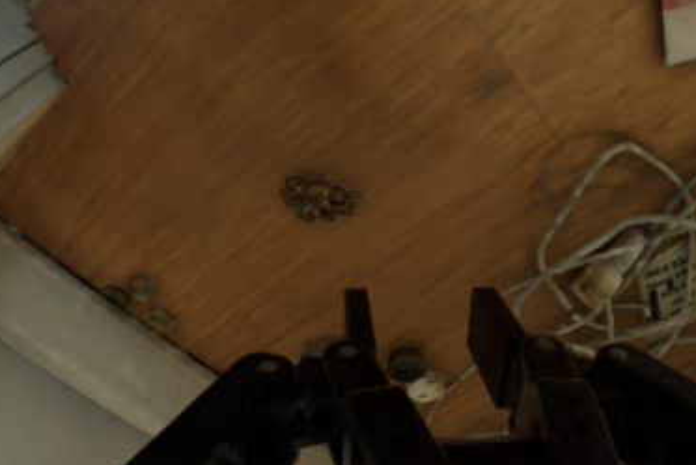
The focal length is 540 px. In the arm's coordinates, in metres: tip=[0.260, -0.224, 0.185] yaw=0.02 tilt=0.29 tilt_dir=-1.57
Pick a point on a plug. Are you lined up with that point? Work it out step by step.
Plug: pixel (594, 279)
Where the gripper would land: (387, 155)
Gap right in the image ≈ 0.123 m
Gap up in the image ≈ -0.061 m
Image right, in the arm's axes = (cos(yaw), sin(yaw)) = (cos(0.02), sin(0.02)) = (1.000, 0.020)
Image up, in the arm's axes = (-sin(yaw), cos(yaw)) = (-0.020, 1.000)
Move = gap right × image right + gap up × image up = 0.123 × (1.000, 0.020) + (-0.061) × (-0.020, 1.000) = (0.124, -0.059) m
Target = tip + move = (0.260, -0.224) + (0.124, -0.059) = (0.384, -0.283) m
Distance to move = √(0.124² + (-0.059)²) = 0.137 m
Lined up (within 0.02 m)? 0.137 ≥ 0.02, so no
